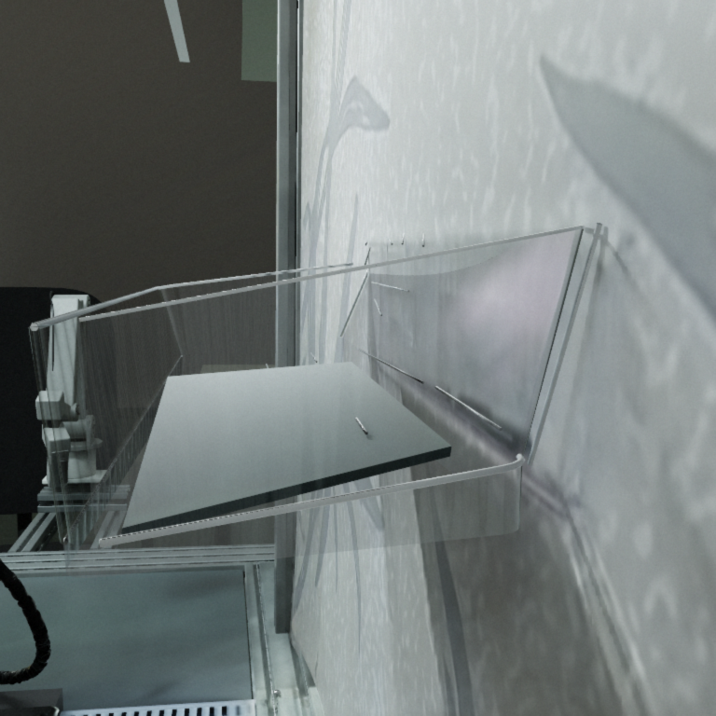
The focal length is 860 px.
Out of the spot at pixel (5, 548) and the clear plastic bin at (133, 426), which one is the farther away? Use a full sentence.
Comparing how far the spot at pixel (5, 548) and the clear plastic bin at (133, 426) are from the camera, the farther is the spot at pixel (5, 548).
Estimate the camera's range to the spot at pixel (282, 2). A rough figure will do. Use a full sentence.
Seen from the camera, the spot at pixel (282, 2) lies at a depth of 3 feet.
Depth to the spot at pixel (10, 370), please. A rough figure will do. Use a full sentence.
Relative to the camera, the spot at pixel (10, 370) sits at a depth of 7 feet.
